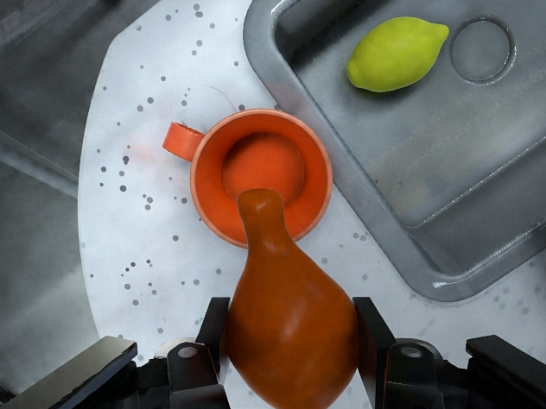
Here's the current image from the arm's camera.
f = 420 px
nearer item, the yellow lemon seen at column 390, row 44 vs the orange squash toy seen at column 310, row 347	orange squash toy
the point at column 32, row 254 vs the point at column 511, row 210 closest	point at column 511, row 210
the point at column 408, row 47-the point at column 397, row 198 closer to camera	point at column 408, row 47
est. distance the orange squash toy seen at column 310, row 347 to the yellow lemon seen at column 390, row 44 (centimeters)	17.3
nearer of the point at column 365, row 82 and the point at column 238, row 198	point at column 238, row 198
